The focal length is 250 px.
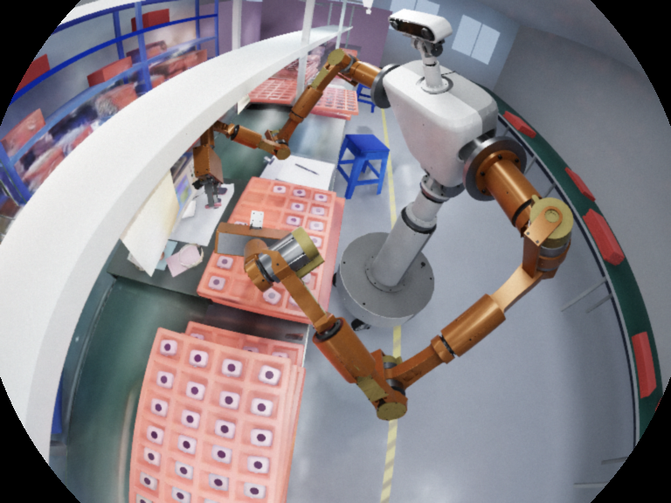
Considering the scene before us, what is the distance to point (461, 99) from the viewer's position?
1.340ft

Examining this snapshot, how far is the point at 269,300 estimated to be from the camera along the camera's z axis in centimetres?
62.3

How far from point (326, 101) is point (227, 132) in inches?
43.59

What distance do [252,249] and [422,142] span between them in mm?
493

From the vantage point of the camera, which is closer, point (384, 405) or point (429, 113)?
point (384, 405)

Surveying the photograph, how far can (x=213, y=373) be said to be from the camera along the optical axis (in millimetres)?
440

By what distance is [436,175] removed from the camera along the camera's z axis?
632mm

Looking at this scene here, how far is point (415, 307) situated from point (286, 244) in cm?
103.8

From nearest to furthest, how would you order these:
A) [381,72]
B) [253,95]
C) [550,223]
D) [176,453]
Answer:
1. [550,223]
2. [176,453]
3. [381,72]
4. [253,95]

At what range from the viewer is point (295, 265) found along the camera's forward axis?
0.320 metres

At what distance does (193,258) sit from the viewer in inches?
26.45

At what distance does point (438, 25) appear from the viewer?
10.72 inches

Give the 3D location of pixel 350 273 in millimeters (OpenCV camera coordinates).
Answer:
(78, 114, 1256)

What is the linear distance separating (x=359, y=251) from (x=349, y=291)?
0.251 metres

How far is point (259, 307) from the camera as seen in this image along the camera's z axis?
607 millimetres

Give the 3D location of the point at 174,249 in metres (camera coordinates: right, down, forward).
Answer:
(-0.520, -0.007, 0.680)

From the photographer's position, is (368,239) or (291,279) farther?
(368,239)
